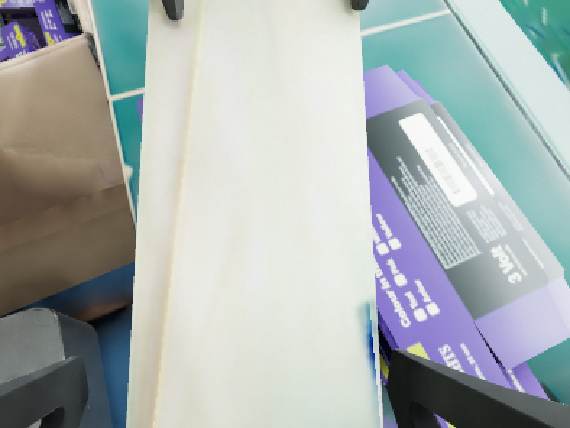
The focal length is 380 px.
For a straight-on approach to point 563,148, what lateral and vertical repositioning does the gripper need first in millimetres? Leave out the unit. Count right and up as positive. [+228, +53]
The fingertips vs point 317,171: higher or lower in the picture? lower
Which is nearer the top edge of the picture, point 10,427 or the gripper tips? the gripper tips
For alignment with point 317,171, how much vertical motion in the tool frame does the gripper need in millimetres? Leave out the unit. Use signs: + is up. +56
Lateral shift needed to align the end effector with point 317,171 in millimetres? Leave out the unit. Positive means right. +23
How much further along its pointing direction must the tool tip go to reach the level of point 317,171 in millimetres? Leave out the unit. 16
